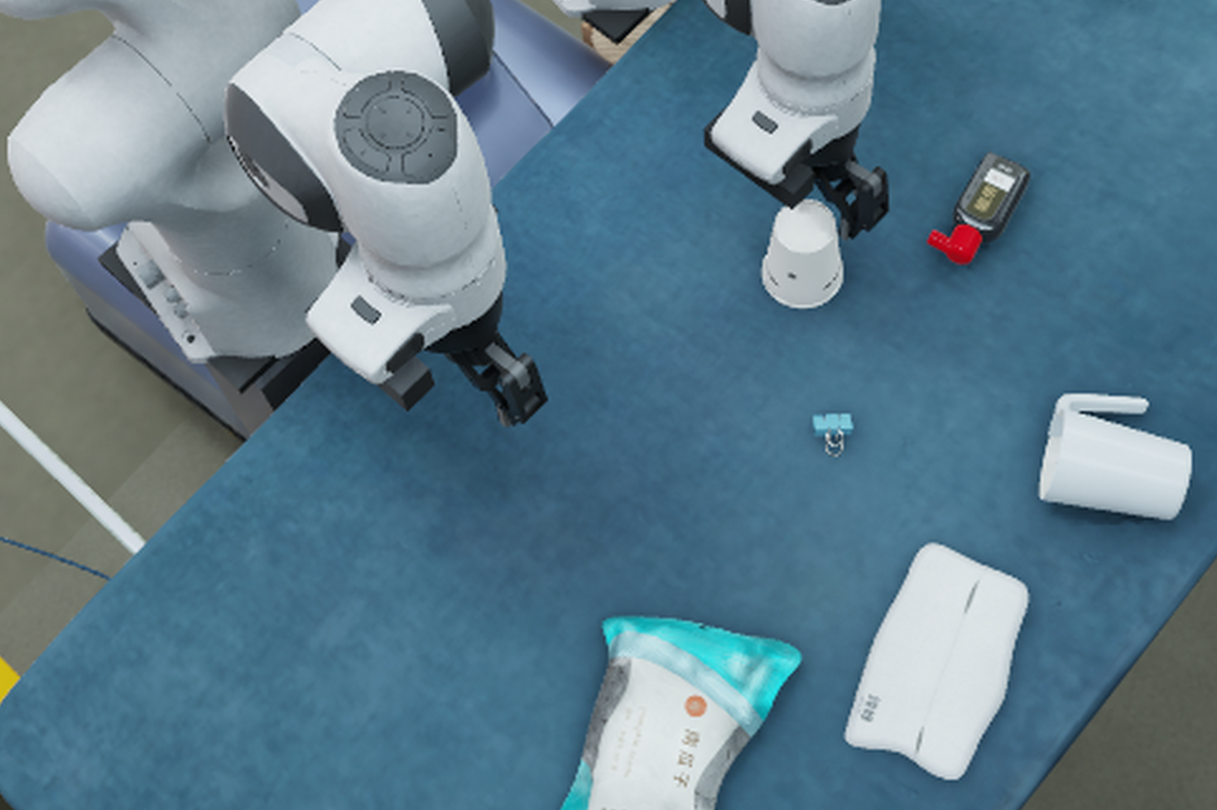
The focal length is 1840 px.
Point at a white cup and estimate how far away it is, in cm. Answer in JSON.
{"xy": [1071, 465], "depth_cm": 151.5}
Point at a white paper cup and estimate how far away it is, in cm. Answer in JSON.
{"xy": [811, 243], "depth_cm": 160.1}
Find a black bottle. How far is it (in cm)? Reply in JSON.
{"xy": [1003, 187], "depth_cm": 166.9}
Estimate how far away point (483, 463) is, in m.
1.63
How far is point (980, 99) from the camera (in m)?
1.74
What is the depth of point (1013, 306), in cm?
165.5
